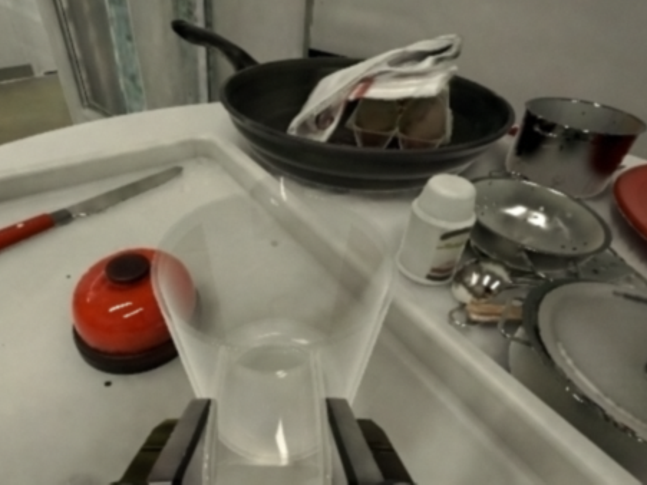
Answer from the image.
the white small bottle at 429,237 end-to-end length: 77 millimetres
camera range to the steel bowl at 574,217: 288 millimetres
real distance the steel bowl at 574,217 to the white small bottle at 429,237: 134 millimetres
